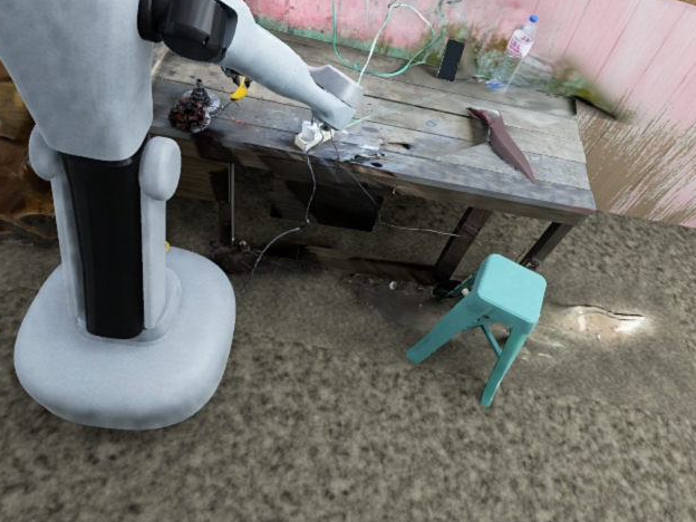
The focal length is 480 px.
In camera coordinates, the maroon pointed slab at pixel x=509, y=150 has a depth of 167 cm.
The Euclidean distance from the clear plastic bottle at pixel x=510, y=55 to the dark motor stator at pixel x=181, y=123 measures 123 cm.
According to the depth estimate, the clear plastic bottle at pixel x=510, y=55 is 180 cm from the camera.
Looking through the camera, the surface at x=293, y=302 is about 188 cm away.
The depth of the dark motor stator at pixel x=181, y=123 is 144 cm.
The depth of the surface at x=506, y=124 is 183 cm.
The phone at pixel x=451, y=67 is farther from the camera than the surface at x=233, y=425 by 31 cm.
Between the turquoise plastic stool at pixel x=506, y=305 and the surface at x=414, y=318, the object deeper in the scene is the surface at x=414, y=318.
